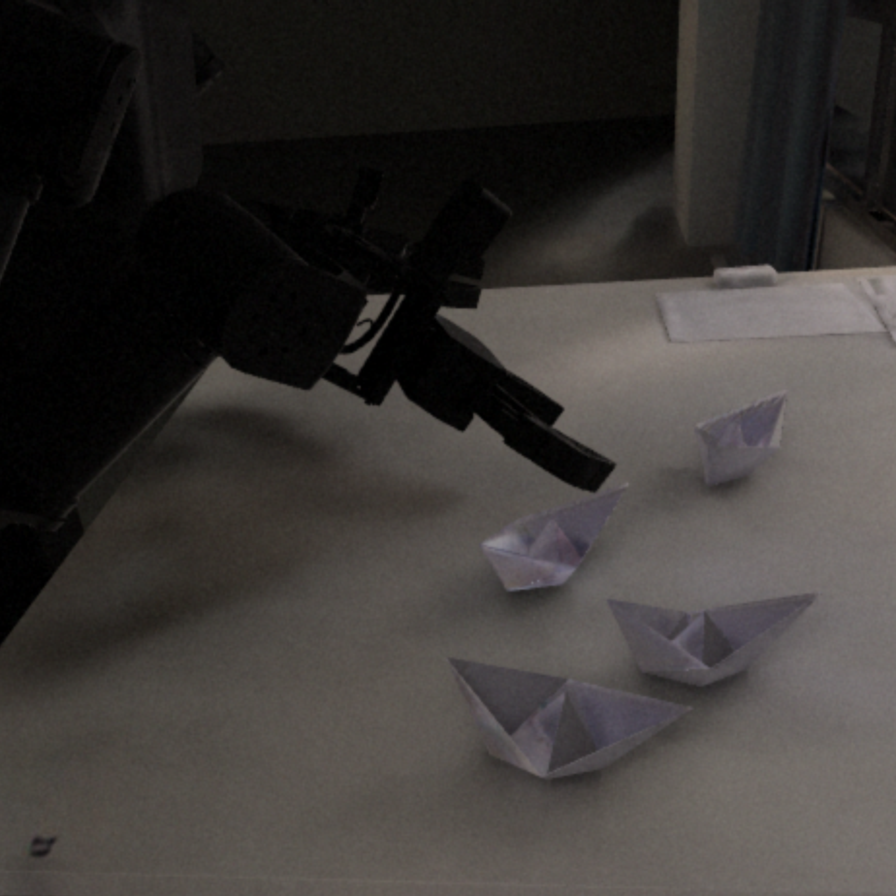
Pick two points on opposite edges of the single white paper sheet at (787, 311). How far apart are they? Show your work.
True span ≈ 29.3 cm
Opposite edges: (663, 317), (864, 308)
Span in pixels = √((864 − 663)² + (317 − 308)²) = 201 px
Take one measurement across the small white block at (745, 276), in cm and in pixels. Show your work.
True span ≈ 9.6 cm
Opposite edges: (713, 279), (775, 274)
Span in pixels = √((775 − 713)² + (279 − 274)²) = 62 px
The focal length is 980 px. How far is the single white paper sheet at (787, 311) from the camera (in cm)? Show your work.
Distance = focal length × true span ÷ span in pixels = 980 × 29.3 ÷ 201 = 142.9 cm
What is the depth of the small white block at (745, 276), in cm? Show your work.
Distance = focal length × true span ÷ span in pixels = 980 × 9.6 ÷ 62 = 151.7 cm
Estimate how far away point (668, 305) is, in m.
1.528
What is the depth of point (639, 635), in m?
0.755
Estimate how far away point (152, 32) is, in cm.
79.2
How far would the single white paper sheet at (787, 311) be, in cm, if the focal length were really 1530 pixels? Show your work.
Distance = focal length × true span ÷ span in pixels = 1530 × 29.3 ÷ 201 = 223.0 cm
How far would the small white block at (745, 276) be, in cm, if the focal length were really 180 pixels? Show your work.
Distance = focal length × true span ÷ span in pixels = 180 × 9.6 ÷ 62 = 27.9 cm
